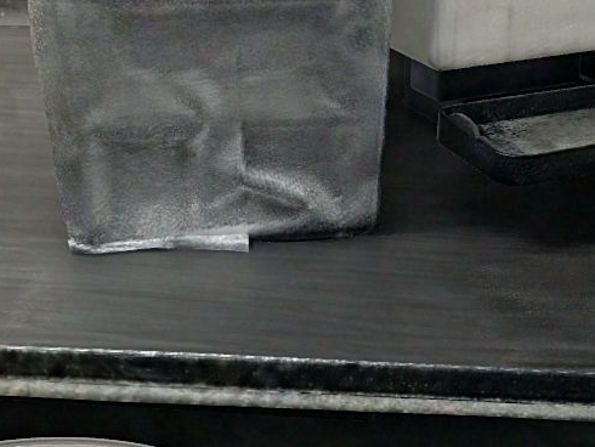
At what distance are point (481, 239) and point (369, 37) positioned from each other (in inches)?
2.64

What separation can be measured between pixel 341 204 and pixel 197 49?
6.0 cm

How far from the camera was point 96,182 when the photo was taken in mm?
337

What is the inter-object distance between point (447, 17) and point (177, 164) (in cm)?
8.5

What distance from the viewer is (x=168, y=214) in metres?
0.348

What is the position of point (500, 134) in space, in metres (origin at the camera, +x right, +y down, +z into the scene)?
(0.059, -0.026, 0.356)

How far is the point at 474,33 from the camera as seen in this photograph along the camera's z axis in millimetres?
352

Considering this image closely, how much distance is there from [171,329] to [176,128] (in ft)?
0.189

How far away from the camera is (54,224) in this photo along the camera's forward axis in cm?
36.1

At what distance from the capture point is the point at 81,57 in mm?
320

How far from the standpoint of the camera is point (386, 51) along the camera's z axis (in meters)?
0.330

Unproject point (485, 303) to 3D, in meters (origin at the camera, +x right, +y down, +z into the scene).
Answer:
(0.047, 0.020, 0.315)

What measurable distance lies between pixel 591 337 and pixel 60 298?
0.132 meters

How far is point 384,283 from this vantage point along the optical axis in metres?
0.325

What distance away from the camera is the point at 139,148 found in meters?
0.333

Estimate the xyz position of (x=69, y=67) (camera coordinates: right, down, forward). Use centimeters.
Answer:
(-5.8, -4.0, 32.0)

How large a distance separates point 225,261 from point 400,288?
0.161 feet

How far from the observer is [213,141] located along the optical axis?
334 mm
